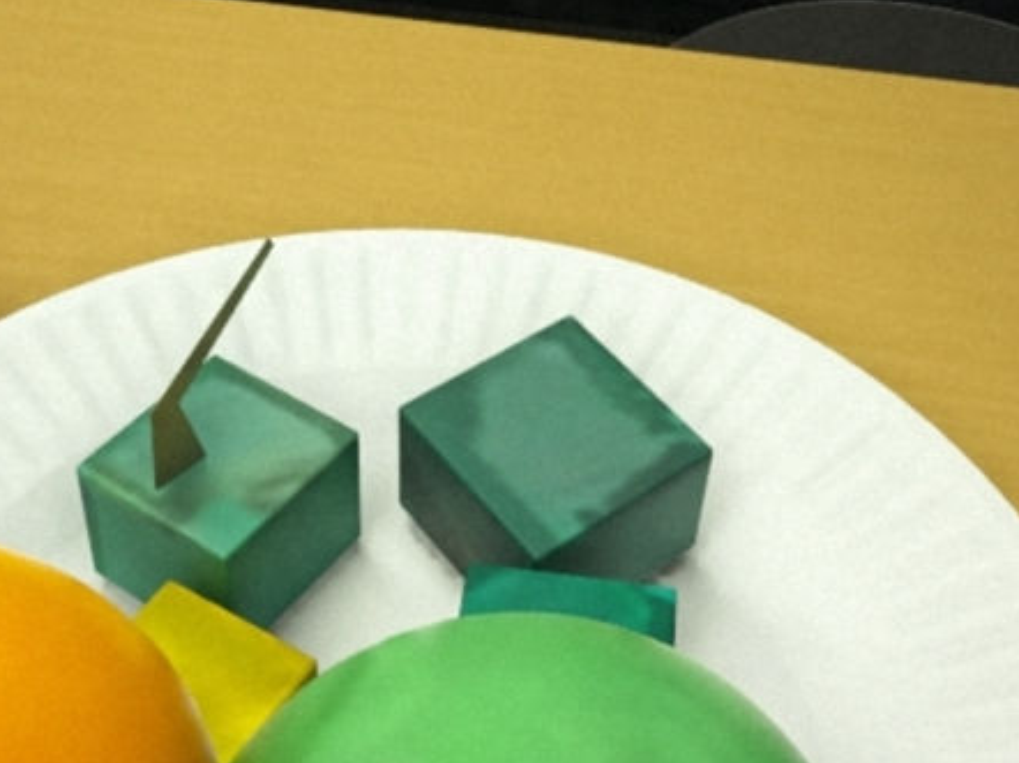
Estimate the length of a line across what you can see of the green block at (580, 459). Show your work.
Actual span ≈ 4.8 cm
Endpoints: (431, 541), (672, 410)
Span in the image = √((672 - 431)² + (541 - 410)²) = 274 px
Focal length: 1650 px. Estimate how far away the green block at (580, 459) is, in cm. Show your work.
Depth = focal length × actual span / span in the image = 1650 × 4.8 / 274 = 28.9 cm
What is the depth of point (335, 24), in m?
0.430
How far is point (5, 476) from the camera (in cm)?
29.0
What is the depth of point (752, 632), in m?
0.281
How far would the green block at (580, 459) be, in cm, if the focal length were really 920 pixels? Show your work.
Depth = focal length × actual span / span in the image = 920 × 4.8 / 274 = 16.1 cm
